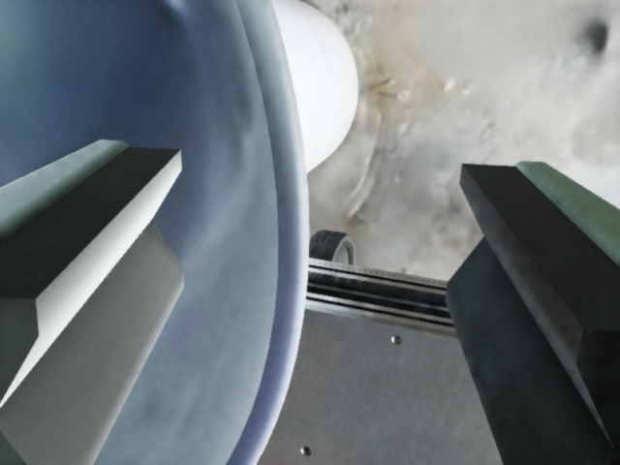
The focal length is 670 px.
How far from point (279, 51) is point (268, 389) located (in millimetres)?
55

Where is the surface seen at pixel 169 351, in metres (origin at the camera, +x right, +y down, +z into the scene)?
(-0.040, 0.033, 0.190)

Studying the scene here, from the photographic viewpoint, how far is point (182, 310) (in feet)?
0.627

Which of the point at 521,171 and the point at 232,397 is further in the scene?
the point at 232,397

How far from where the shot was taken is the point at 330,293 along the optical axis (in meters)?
0.803

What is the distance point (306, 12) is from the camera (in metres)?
0.918

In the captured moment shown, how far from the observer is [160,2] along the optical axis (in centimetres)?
16.7

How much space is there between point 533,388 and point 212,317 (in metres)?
0.124

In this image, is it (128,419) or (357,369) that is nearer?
(128,419)

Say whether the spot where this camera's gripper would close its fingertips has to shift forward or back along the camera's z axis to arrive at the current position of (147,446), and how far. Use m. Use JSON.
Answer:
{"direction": "forward", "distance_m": 0.073}

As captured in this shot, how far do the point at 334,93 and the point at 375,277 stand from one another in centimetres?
25.8

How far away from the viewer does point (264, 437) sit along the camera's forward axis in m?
0.117

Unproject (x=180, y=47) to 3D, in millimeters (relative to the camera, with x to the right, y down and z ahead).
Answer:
(-33, -46, 170)

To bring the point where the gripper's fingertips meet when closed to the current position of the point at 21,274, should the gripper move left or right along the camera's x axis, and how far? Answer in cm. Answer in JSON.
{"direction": "left", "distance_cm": 2.4}

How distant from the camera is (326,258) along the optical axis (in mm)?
948

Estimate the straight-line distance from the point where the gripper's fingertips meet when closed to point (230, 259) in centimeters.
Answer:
8.2

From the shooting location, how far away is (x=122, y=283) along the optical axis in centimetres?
8.2

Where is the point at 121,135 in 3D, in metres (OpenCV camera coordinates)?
(-0.051, -0.027, 0.184)

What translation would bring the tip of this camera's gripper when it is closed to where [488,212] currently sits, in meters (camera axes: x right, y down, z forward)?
(0.019, -0.001, -0.022)

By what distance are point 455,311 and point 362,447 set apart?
0.681 metres

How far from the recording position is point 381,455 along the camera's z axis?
0.731 meters

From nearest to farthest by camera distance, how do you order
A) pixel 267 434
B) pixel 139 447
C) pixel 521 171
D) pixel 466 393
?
pixel 521 171
pixel 267 434
pixel 139 447
pixel 466 393

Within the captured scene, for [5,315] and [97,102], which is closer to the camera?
[5,315]

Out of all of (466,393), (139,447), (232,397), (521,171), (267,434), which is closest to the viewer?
(521,171)

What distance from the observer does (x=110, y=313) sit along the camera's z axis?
7.6cm

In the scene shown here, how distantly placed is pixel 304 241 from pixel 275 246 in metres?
0.051
